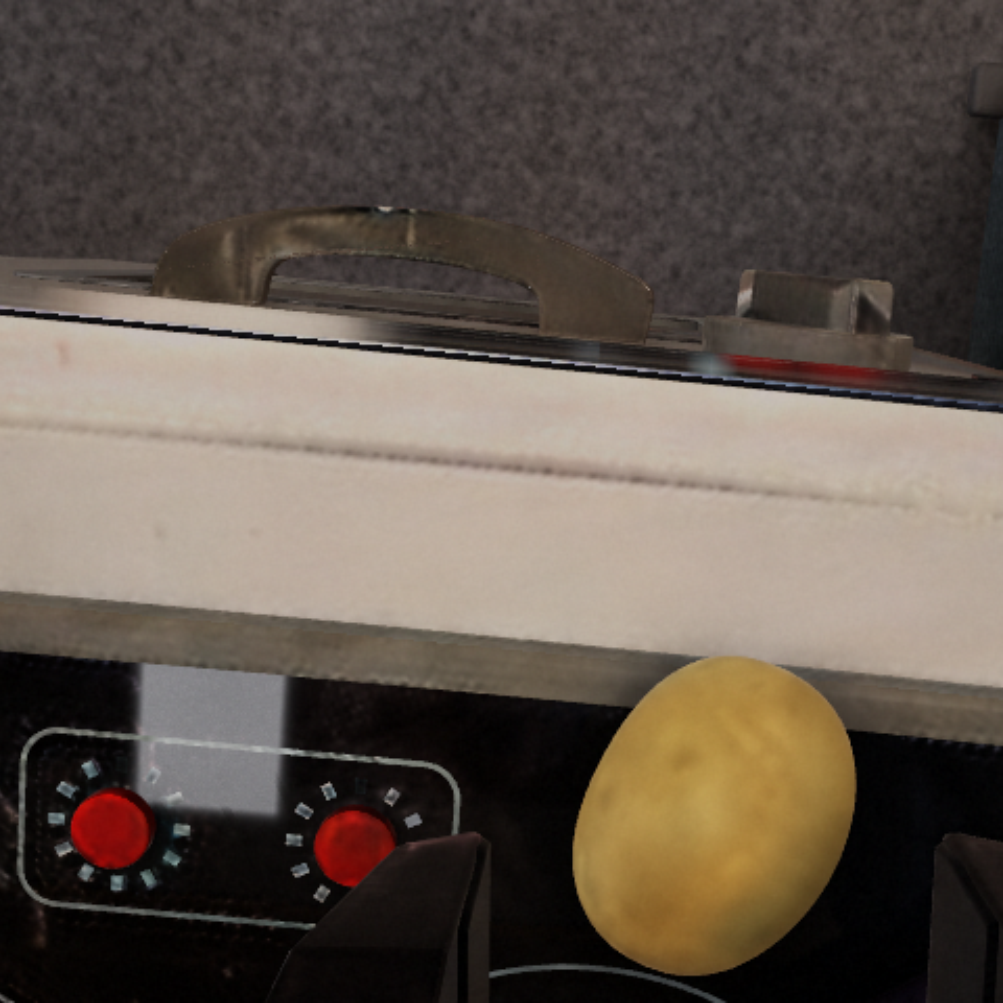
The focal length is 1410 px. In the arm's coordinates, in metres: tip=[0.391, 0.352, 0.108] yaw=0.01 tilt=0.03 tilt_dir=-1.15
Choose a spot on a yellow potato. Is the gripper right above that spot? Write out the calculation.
Yellow potato: pixel (713, 843)
Spot straight below the gripper: (696, 871)
Offset right in the picture ≈ 0.002 m
Offset up in the picture ≈ 0.004 m
Picture right, in the arm's axes = (cos(yaw), sin(yaw)) = (cos(0.01), sin(0.01)) = (1.000, 0.010)
Picture up, in the arm's axes = (-sin(yaw), cos(yaw)) = (-0.010, 1.000)
Move = offset right * picture right + offset up * picture up = 0.002 * (1.000, 0.010) + 0.004 * (-0.010, 1.000) = (0.002, 0.004) m
Target = tip + move = (0.391, 0.352) + (0.002, 0.004) = (0.393, 0.356) m
Distance to move = sqrt(0.002^2 + 0.004^2) = 0.004 m
Lined up (within 0.02 m)? 0.004 < 0.02, so yes
